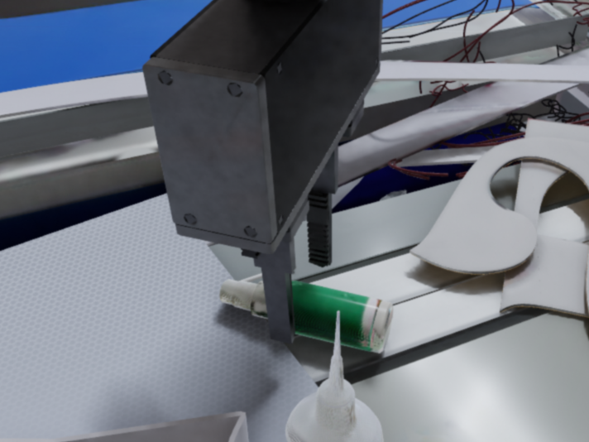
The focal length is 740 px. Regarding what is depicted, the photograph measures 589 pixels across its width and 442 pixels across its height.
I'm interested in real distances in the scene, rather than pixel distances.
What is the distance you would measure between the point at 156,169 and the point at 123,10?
0.291 meters

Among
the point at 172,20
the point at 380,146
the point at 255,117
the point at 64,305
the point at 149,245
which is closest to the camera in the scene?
the point at 255,117

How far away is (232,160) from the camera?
0.271 meters

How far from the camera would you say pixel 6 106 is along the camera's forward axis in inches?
23.56

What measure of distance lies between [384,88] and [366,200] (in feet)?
0.432

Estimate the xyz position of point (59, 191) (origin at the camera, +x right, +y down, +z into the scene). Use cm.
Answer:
(-20.1, -2.5, 66.5)

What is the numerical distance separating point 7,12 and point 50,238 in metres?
0.477

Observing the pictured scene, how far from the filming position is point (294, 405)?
0.399 m

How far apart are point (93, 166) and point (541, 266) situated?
0.393 meters

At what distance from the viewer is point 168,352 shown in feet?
1.407

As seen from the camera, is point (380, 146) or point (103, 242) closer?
point (103, 242)

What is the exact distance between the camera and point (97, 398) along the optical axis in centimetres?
40.7

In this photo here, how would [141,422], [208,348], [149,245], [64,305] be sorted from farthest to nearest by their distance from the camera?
[149,245], [64,305], [208,348], [141,422]

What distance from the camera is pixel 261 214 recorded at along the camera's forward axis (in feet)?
0.929

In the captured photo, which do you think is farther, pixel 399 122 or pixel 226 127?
pixel 399 122

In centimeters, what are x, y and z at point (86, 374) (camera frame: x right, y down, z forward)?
(-11.2, 8.4, 41.9)

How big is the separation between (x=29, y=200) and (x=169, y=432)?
1.260 ft

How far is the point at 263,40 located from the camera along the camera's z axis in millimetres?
270

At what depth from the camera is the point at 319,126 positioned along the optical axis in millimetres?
320

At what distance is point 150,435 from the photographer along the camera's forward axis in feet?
1.092

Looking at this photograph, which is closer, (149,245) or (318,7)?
(318,7)

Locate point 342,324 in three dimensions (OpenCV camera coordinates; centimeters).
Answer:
(2.7, 5.8, 41.4)

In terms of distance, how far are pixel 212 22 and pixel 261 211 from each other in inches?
2.88
